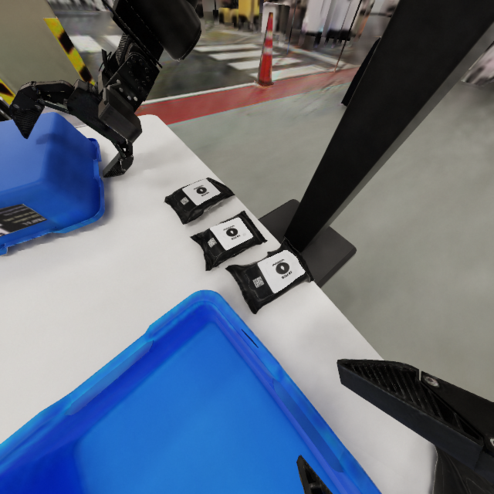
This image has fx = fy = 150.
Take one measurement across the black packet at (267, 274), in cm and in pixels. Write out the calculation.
True size ≈ 12.4 cm
Endpoints: (240, 290), (301, 255)
Apparent size = √((301 - 240)² + (290 - 255)²) = 70 px
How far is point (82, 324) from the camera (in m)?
0.22
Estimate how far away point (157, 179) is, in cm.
37.8
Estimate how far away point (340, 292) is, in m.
1.03
